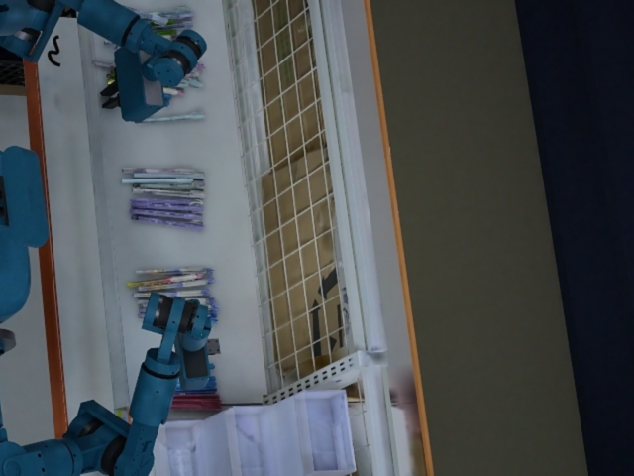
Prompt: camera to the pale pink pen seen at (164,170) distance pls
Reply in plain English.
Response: It's about 4.35 m away.

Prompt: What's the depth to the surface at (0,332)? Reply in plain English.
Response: Roughly 3.59 m.

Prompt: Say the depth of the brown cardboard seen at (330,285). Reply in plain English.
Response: Close to 4.16 m.

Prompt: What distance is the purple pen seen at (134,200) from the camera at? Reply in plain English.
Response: I'd estimate 4.30 m.

